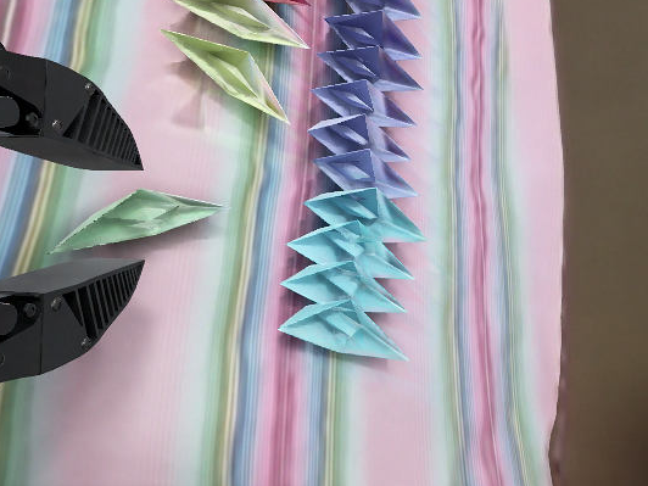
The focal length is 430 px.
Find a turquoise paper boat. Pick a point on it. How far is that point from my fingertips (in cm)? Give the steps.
Where the fingertips would meet: pixel (116, 214), depth ≈ 18.1 cm
Turquoise paper boat: pixel (329, 324), depth ≈ 26.3 cm
Ahead = object depth - fingertip depth = 26.3 - 18.1 = 8.2 cm
Right of the fingertips ≈ 10.1 cm
Down from the fingertips ≈ 7.1 cm
Distance = √(ahead² + right² + down²) = √(8.2² + 10.1² + 7.1²) = 14.8 cm
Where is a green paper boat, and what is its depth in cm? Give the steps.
Position in the image: (139, 207)
Edge pixels: (132, 192), (140, 237)
Size in the image = √((140 - 132)² + (237 - 192)²) = 46 px
True size ≈ 2.3 cm
Depth = focal length · true size / size in the image = 430 · 2.3 / 46 = 21.5 cm
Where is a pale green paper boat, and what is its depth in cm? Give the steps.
Position in the image: (238, 82)
Edge pixels: (218, 83), (246, 51)
Size in the image = √((246 - 218)² + (83 - 51)²) = 43 px
True size ≈ 2.6 cm
Depth = focal length · true size / size in the image = 430 · 2.6 / 43 = 26.0 cm
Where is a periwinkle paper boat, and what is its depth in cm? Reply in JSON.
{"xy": [383, 71], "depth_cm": 30.5}
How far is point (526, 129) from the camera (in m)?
0.393
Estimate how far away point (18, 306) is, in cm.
11.8
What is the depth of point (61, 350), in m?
0.124
